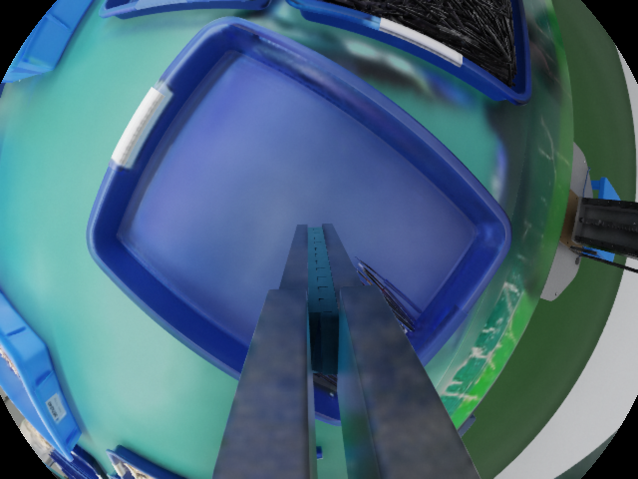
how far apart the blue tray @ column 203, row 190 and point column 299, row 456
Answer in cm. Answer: 13.6 cm.
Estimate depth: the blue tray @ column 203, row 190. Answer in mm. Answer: 125 mm.
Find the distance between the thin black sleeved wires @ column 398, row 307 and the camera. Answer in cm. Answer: 13.6 cm.
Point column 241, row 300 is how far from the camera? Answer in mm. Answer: 135 mm.
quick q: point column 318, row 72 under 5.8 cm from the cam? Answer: No.
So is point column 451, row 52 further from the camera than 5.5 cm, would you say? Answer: Yes.
